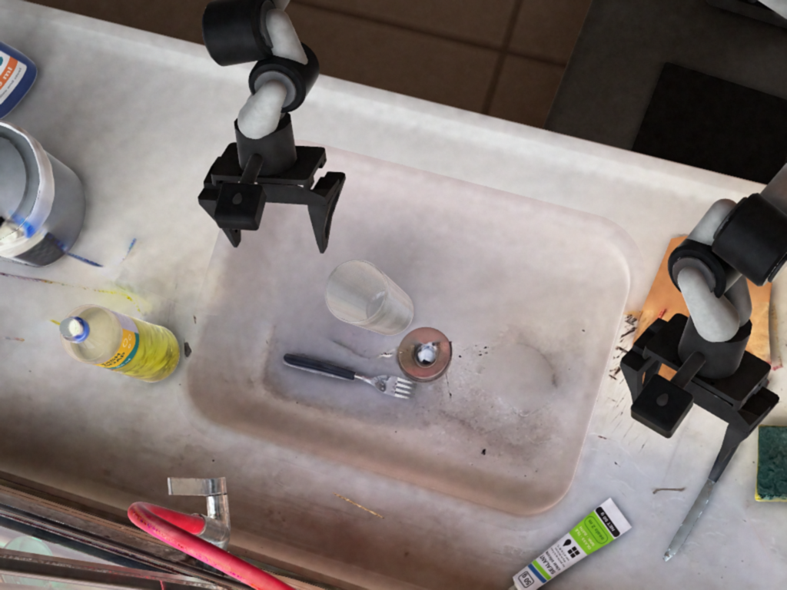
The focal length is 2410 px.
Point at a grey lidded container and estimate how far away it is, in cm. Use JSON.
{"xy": [58, 234], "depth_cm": 262.1}
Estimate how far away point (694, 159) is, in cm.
320.0
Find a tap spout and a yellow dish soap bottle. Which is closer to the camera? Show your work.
Tap spout: pixel (171, 525), depth: about 204.9 cm
Yellow dish soap bottle: pixel (147, 354), depth: about 253.5 cm
Depths: 204.9 < 253.5
Closer: tap spout
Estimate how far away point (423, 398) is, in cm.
264.4
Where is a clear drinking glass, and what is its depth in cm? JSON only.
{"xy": [349, 288], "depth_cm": 260.4}
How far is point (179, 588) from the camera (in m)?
2.104
